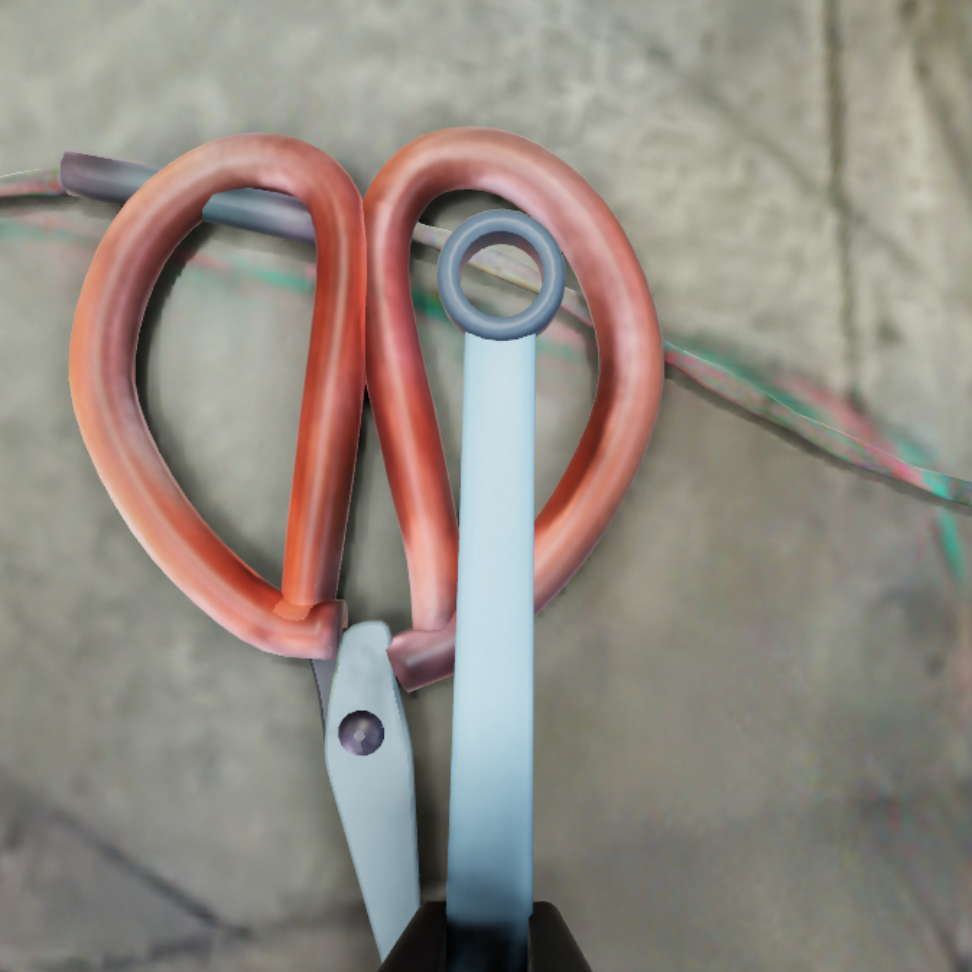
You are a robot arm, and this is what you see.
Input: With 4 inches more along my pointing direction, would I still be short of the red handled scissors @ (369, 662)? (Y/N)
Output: N
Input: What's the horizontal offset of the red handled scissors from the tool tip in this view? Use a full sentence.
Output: To be in line with the red handled scissors, the fingertips should slide 1.0 inches to the left.
